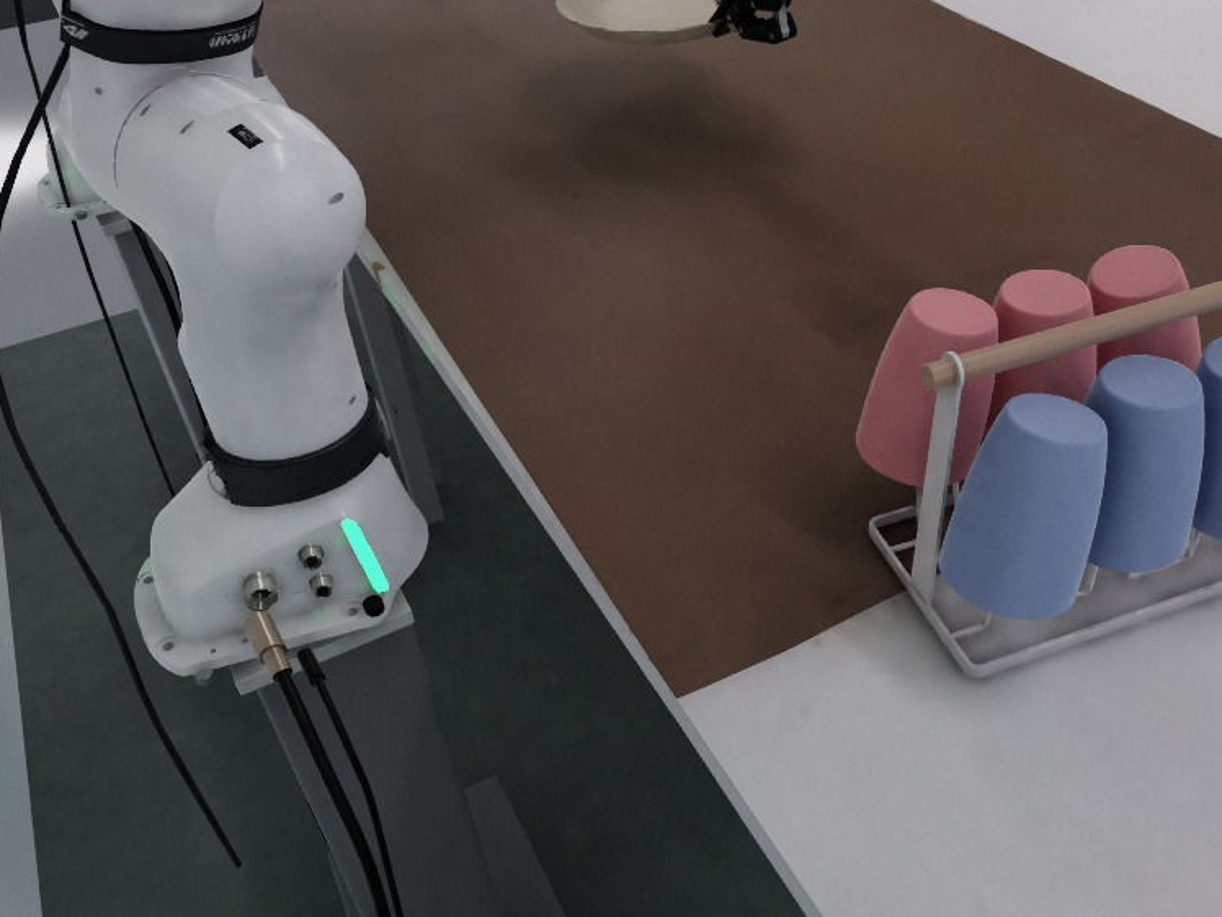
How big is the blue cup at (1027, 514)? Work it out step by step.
Actual span ≈ 12.0 cm
Edges: (995, 612), (1066, 399)
Apparent span = √((1066 - 995)² + (612 - 399)²) = 225 px
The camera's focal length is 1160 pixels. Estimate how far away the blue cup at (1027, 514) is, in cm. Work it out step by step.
Depth = focal length × actual span / apparent span = 1160 × 12.0 / 225 = 61.9 cm
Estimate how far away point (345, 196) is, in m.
0.66
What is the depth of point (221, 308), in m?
0.70
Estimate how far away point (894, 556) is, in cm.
74.3
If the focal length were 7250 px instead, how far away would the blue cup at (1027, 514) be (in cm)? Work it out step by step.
Depth = focal length × actual span / apparent span = 7250 × 12.0 / 225 = 386.7 cm
